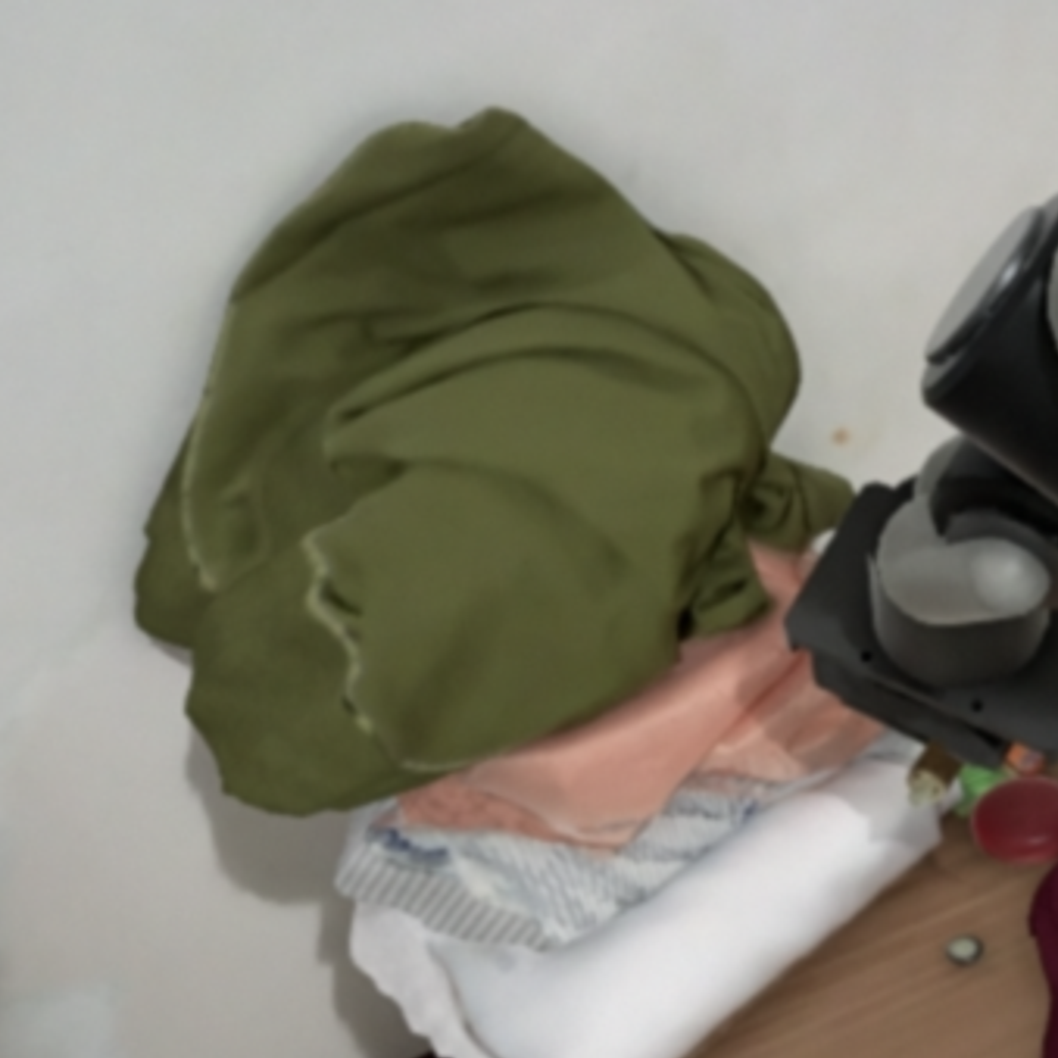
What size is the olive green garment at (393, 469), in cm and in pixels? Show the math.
Physical size ≈ 27.8 cm
Edge pixels: (134, 604), (758, 280)
Size in pixels = √((758 − 134)² + (604 − 280)²) = 703 px
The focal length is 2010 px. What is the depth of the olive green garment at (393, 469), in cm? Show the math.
Depth = focal length × physical size / size in pixels = 2010 × 27.8 / 703 = 79.5 cm
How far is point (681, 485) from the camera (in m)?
0.709
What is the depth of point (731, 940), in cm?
75.8
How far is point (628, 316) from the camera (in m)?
0.741
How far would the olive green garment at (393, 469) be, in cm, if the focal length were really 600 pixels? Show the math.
Depth = focal length × physical size / size in pixels = 600 × 27.8 / 703 = 23.7 cm
